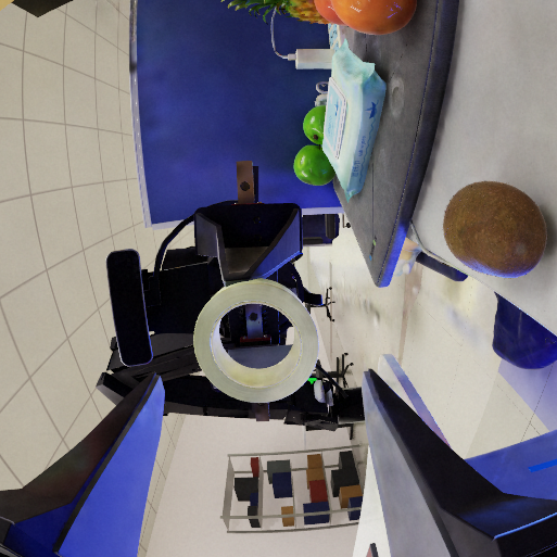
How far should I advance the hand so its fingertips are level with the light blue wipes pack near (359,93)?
Roughly 314 mm
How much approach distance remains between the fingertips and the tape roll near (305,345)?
Roughly 12 mm
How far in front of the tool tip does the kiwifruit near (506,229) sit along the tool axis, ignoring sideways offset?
Roughly 59 mm
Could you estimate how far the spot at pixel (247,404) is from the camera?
Roughly 461 mm
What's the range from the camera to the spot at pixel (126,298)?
Roughly 186 mm
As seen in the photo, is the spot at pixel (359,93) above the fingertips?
Yes
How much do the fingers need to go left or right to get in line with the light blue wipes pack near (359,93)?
100 mm right
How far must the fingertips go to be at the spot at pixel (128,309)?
Roughly 123 mm
